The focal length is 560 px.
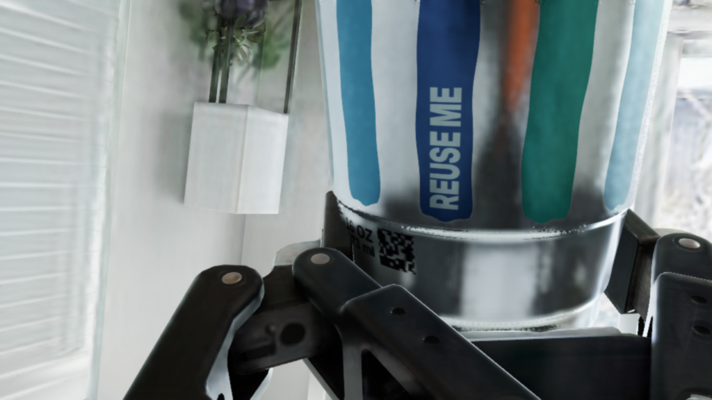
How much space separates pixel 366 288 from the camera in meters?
0.108

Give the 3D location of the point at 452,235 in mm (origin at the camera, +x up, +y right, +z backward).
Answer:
(-7, 20, -113)

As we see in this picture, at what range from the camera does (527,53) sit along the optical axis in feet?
0.320

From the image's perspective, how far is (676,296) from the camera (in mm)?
96

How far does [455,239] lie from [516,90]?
32 mm

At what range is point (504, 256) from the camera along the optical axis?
0.370ft

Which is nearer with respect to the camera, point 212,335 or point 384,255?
point 212,335

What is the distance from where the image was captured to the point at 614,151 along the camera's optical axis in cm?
11.0

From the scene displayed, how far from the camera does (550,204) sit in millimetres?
108

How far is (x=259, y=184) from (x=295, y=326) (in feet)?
5.375

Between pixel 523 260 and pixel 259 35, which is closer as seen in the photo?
pixel 523 260

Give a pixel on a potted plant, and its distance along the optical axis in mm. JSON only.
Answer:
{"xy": [252, 14], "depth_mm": 1721}

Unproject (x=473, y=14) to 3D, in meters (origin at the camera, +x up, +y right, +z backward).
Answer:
(0.032, 0.020, -0.096)

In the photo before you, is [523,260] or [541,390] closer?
[541,390]

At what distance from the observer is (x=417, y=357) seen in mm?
84

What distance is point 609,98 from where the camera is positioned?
0.342 feet

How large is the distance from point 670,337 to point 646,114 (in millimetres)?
50
